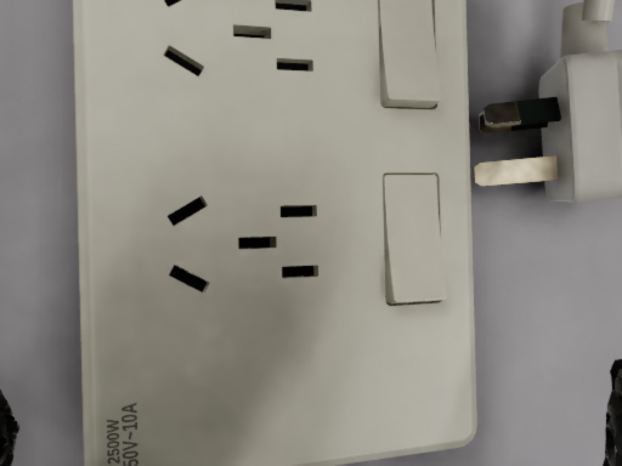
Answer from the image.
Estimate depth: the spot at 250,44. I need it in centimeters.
13.1
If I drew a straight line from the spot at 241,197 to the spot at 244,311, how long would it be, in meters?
0.023
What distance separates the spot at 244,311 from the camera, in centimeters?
13.0
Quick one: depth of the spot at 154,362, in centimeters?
12.4
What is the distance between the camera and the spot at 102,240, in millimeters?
122
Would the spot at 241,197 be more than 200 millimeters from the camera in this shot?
No.
